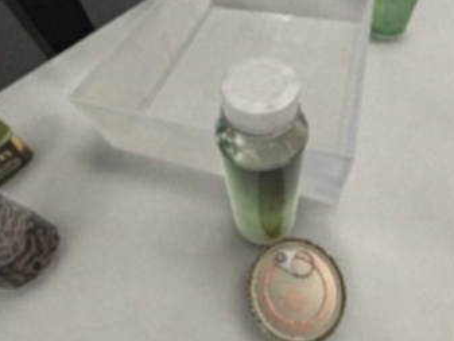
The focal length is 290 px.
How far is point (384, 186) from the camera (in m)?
0.301
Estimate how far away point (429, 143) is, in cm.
33.0
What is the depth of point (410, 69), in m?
0.404
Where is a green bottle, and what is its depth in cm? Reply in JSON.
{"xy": [264, 193], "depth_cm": 17.8}
